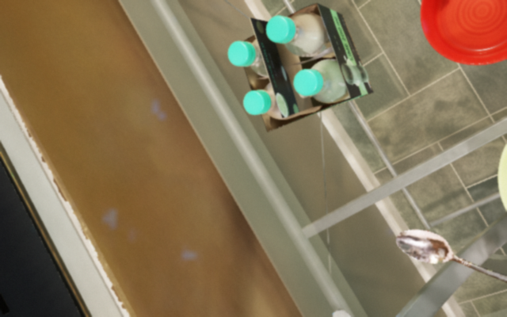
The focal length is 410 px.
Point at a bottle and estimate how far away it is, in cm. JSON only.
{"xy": [334, 76], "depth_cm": 43.5}
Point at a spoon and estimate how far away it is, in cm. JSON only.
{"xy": [432, 252], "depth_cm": 53.3}
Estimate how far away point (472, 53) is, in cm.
46.9
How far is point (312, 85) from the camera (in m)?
0.397
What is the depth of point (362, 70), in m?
0.509
